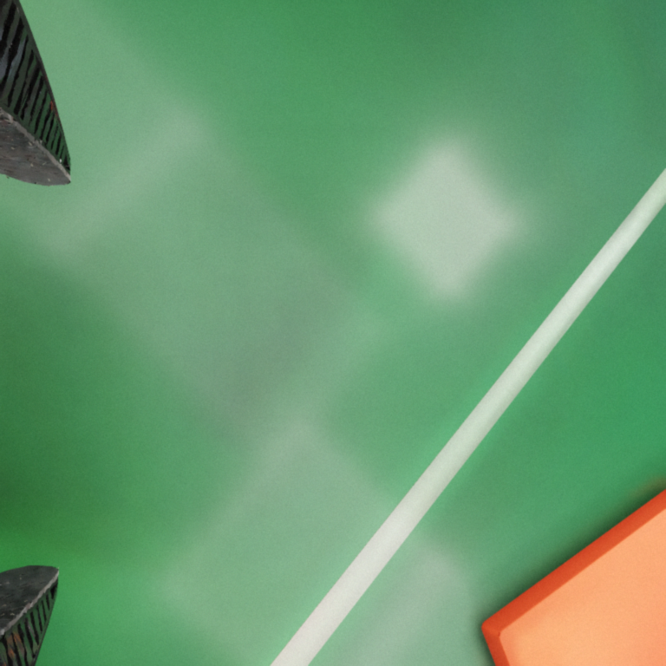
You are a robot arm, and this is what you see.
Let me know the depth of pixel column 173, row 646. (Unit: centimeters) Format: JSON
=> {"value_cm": 25}
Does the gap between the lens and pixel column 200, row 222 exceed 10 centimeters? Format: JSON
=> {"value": true}
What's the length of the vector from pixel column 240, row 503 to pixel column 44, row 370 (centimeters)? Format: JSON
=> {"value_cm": 8}
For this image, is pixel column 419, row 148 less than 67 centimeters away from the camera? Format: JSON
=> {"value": true}
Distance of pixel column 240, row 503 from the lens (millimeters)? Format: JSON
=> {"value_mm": 258}
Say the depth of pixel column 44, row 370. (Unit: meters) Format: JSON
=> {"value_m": 0.23}
